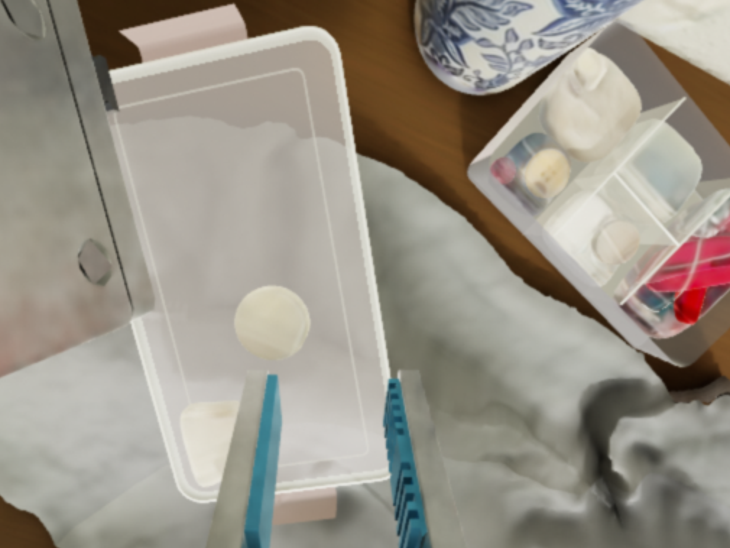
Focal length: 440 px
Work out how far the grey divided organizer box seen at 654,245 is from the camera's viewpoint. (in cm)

approximately 26.4 centimeters

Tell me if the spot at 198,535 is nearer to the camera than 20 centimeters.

no

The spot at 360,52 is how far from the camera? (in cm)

approximately 24.8 centimeters

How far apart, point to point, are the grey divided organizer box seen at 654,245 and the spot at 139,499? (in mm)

approximately 337 millimeters

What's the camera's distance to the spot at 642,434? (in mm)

approximately 257 millimeters

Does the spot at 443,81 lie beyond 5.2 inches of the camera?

yes

